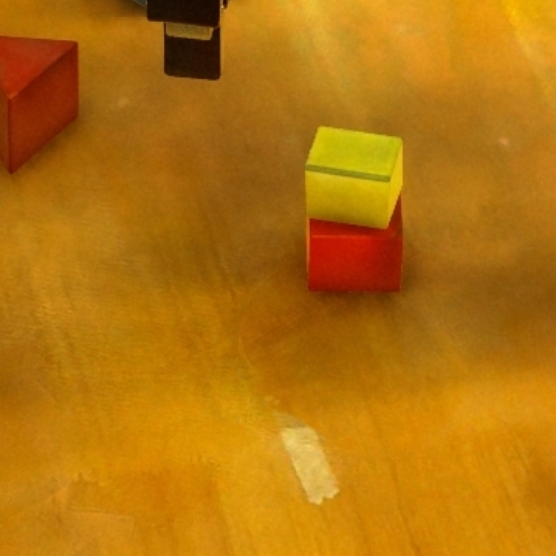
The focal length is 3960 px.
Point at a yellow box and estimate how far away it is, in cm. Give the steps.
Location: (343, 171)
Endpoints: (347, 222), (360, 131)
Size in the image = sqrt((360 - 347)^2 + (222 - 131)^2) = 92 px
Real size ≈ 3.6 cm
Depth = focal length * real size / size in the image = 3960 * 3.6 / 92 = 155.0 cm
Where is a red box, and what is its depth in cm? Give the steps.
Location: (335, 247)
Endpoints: (306, 241), (404, 241)
Size in the image = 404 - 306 = 98 px
Real size ≈ 3.8 cm
Depth = focal length * real size / size in the image = 3960 * 3.8 / 98 = 153.6 cm
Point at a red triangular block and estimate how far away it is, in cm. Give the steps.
Location: (36, 89)
Endpoints: (21, 37), (21, 165)
Size in the image = 165 - 37 = 128 px
Real size ≈ 5.2 cm
Depth = focal length * real size / size in the image = 3960 * 5.2 / 128 = 160.9 cm
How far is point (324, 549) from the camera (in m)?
1.47
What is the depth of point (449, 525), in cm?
147.9
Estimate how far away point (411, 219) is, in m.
1.61
